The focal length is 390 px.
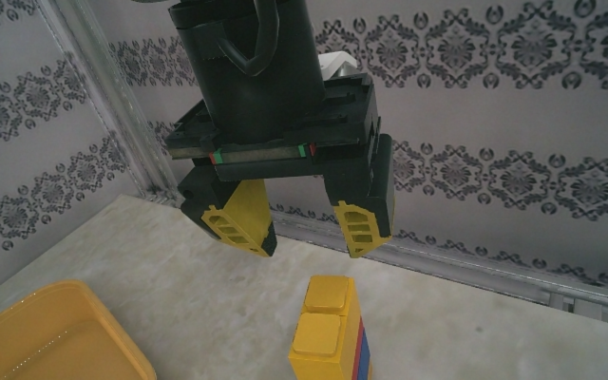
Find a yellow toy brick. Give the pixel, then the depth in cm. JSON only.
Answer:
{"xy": [321, 291], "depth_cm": 26.3}

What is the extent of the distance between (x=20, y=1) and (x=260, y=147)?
569mm

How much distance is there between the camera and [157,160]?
718 millimetres

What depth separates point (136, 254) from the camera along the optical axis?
54.2cm

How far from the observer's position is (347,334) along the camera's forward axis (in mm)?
246

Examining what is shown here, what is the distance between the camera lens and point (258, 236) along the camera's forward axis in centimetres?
23.4

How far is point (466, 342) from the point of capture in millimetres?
336

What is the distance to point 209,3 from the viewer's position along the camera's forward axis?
0.14 metres

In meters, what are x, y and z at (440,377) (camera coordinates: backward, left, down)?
(-0.317, -0.112, 0.154)

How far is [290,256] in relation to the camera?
18.56 inches

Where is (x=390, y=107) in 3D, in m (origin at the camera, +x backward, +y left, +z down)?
(-0.411, -0.092, -0.087)

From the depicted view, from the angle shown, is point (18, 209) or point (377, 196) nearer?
point (377, 196)

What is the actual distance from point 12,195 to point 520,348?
2.139 ft

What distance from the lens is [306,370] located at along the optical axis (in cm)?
23.8

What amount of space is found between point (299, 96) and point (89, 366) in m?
0.39

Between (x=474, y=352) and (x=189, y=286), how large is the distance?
31.5 centimetres

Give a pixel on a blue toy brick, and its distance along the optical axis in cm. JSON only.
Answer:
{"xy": [364, 363], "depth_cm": 29.8}

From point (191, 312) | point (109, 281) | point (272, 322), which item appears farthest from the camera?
point (109, 281)

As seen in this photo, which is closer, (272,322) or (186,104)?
(272,322)
